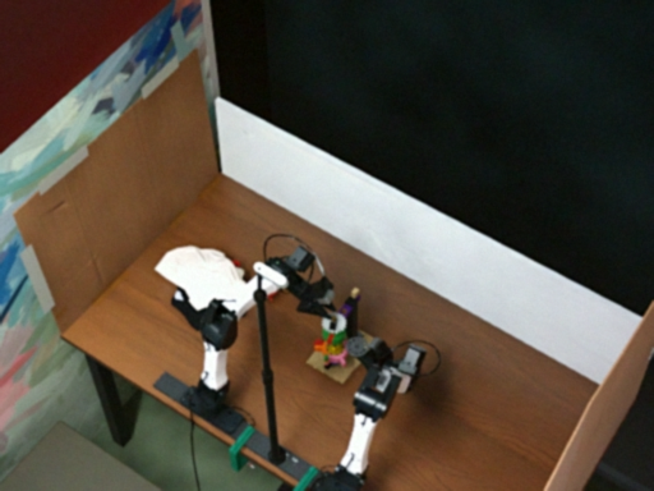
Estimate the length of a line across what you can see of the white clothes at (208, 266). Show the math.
Physical span ~ 17.6 cm
Opposite edges: (186, 290), (221, 253)
Apparent span = sqrt((221 - 186)**2 + (290 - 253)**2) = 51 px
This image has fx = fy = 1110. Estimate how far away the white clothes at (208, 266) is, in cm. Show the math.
Depth = focal length * physical span / apparent span = 1110 * 17.6 / 51 = 383.1 cm
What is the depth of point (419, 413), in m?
3.409
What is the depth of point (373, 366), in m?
3.037
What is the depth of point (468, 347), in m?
3.554
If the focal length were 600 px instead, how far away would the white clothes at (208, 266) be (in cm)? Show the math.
Depth = focal length * physical span / apparent span = 600 * 17.6 / 51 = 207.1 cm
